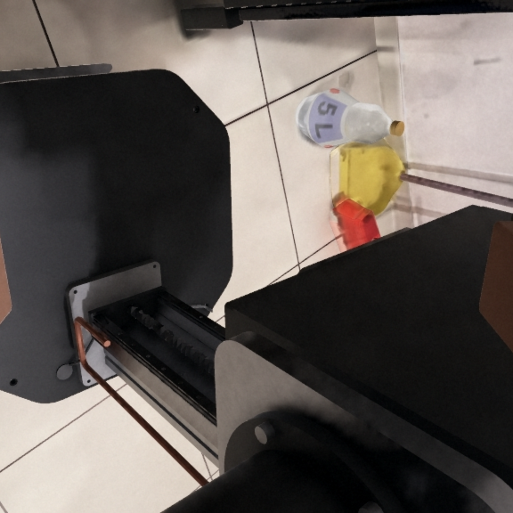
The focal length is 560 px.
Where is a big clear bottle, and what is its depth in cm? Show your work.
Position in the image: (321, 124)
Endpoints: (347, 92), (351, 141)
Apparent span = √((351 - 347)² + (141 - 92)²) = 49 px
Physical span ≈ 13.3 cm
Distance from the camera = focal length × physical span / apparent span = 560 × 13.3 / 49 = 152.0 cm
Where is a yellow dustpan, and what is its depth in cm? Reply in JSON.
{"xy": [385, 170], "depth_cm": 180.9}
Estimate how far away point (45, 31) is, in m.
1.073
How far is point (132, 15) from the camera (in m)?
1.172
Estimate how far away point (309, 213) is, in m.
1.708
